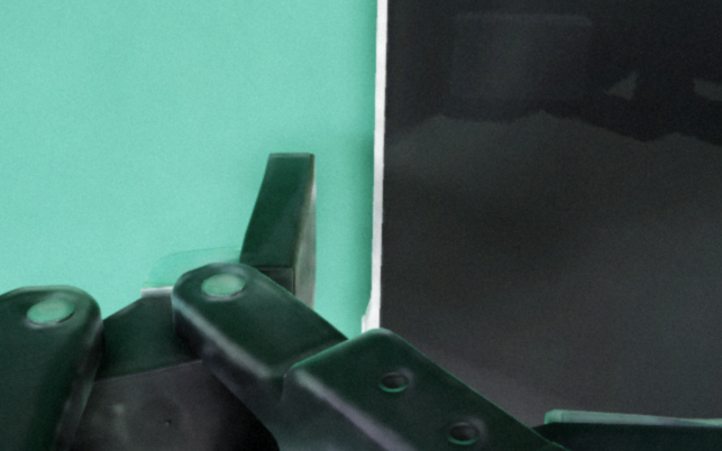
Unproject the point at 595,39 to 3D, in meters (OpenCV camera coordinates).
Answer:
(0.036, -0.029, 0.153)

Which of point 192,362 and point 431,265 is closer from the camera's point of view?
point 192,362

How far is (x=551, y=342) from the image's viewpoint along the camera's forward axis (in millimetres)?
180

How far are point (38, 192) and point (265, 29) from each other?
0.053 m

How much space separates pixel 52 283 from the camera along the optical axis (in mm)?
189

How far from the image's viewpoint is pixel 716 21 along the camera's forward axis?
15.2 cm

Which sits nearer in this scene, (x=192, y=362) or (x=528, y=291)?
(x=192, y=362)

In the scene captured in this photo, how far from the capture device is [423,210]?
16.8 cm

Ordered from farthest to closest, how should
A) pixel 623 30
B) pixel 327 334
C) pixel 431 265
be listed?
pixel 431 265
pixel 623 30
pixel 327 334

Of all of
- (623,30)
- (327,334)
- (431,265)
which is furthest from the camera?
(431,265)

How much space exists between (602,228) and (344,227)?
1.80 inches

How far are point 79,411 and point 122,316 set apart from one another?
1.9 cm

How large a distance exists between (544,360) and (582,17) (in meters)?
0.064

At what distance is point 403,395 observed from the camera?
0.089 m

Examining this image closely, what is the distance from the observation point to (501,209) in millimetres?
168

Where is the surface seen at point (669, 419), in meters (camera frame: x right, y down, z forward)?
(0.031, 0.019, 0.099)

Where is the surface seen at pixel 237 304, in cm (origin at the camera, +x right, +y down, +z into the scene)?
(-1.4, 0.9, 11.0)

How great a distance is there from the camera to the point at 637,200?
166 mm

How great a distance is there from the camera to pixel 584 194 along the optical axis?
166 mm

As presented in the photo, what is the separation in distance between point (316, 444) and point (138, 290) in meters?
0.103

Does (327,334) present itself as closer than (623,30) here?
Yes

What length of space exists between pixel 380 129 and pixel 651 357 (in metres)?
0.067

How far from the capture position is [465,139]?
16.2cm
